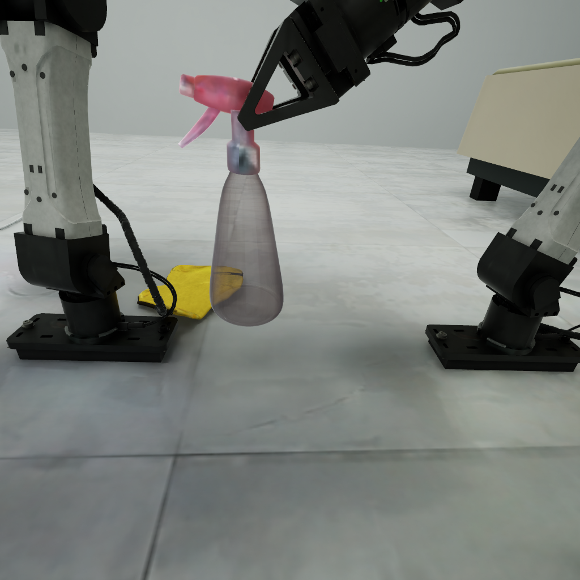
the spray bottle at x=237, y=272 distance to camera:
360 mm
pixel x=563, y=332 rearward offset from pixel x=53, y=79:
158 mm
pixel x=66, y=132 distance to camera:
353 mm
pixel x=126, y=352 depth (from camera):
450 mm
